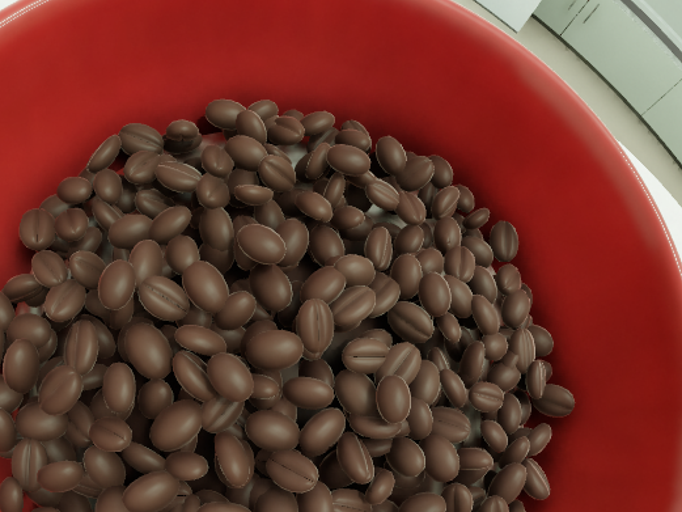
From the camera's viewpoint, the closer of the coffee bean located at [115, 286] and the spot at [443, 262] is the coffee bean located at [115, 286].
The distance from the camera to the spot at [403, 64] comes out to 10 cm.
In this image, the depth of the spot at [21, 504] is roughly 5 cm.
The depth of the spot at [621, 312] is 8 cm.
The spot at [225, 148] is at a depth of 9 cm.
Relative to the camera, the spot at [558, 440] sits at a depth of 9 cm.
